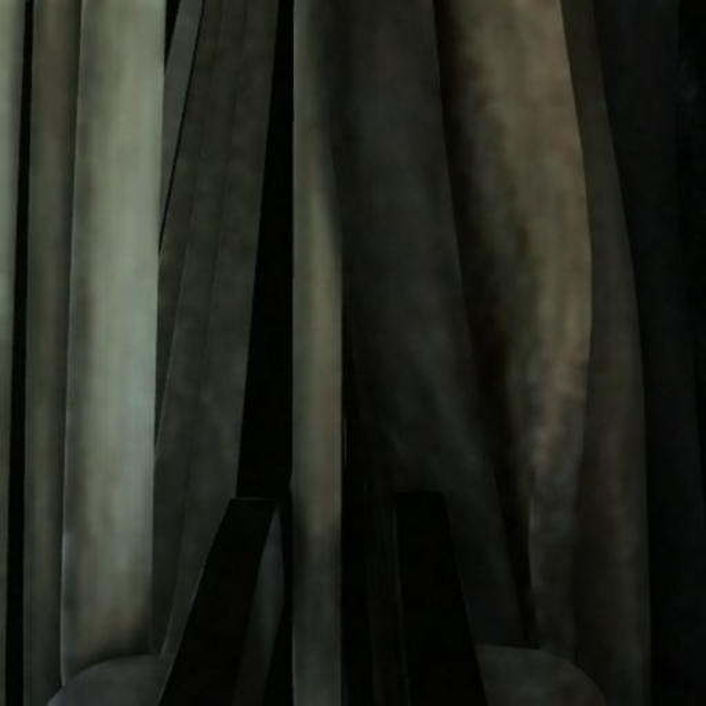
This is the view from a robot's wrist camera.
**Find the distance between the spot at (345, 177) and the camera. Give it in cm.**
8.0

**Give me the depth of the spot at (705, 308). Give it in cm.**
6.3

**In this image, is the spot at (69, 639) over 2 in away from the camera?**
yes

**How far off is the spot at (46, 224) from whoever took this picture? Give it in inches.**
2.9

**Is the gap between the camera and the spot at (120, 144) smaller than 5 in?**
yes

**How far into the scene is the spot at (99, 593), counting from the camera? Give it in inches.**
2.5

